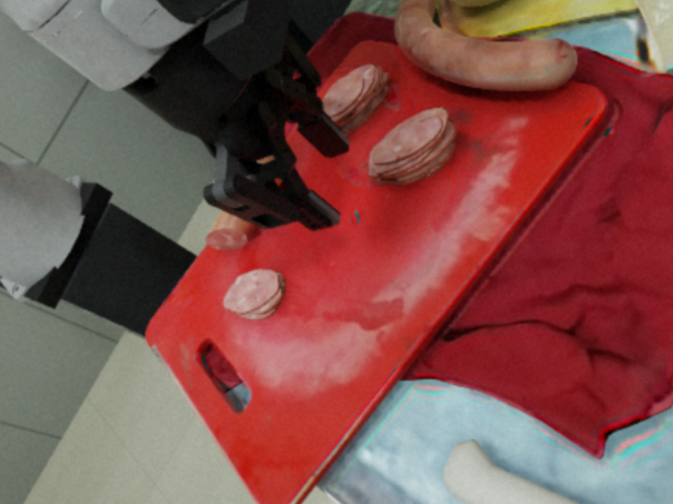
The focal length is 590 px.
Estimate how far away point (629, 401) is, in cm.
29.5
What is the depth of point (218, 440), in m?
0.454
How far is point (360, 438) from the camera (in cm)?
39.1
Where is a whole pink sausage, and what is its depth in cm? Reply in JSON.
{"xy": [434, 51], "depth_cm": 43.2}
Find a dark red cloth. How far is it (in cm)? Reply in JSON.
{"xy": [567, 329], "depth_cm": 32.9}
